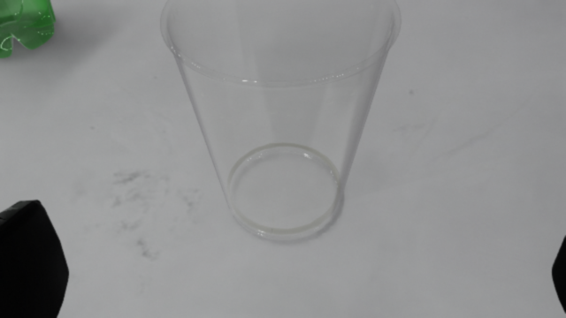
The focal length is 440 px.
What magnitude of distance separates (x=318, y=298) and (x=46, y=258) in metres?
0.12

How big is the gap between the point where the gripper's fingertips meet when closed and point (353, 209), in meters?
0.12

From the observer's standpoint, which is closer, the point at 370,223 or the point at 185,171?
the point at 370,223

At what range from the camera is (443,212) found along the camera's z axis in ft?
0.67

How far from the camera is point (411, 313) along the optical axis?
0.17 m

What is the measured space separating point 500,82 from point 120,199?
0.730 ft

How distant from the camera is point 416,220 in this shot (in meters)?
0.20

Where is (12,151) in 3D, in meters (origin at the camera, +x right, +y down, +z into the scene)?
(-0.141, -0.004, 0.232)

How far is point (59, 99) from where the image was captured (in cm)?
25.9

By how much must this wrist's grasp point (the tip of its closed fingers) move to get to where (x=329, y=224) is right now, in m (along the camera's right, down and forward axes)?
(0.015, 0.014, 0.111)

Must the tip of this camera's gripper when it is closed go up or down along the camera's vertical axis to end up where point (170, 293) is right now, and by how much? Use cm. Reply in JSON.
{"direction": "down", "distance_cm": 3.9}

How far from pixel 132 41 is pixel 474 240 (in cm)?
24.1

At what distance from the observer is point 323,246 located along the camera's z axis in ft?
0.63

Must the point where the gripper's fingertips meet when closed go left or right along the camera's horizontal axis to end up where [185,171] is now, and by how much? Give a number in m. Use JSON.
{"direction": "left", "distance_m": 0.054}

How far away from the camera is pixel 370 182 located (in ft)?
0.71

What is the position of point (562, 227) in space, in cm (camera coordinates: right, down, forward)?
(12.4, 3.0, 19.7)

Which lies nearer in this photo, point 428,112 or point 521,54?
point 428,112

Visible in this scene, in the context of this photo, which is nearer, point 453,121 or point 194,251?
point 194,251

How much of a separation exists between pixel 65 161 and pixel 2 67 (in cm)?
10.4

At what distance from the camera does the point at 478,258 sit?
0.615 feet

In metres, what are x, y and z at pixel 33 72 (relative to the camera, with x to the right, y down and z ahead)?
(-0.155, -0.054, 0.277)

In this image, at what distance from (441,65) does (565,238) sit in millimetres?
207

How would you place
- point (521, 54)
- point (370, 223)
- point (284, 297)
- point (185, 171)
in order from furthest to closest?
point (521, 54)
point (185, 171)
point (370, 223)
point (284, 297)

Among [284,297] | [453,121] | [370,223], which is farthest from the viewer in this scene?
[453,121]

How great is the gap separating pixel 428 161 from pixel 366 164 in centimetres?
3.1

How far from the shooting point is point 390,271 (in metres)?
0.18

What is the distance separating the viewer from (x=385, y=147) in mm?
231
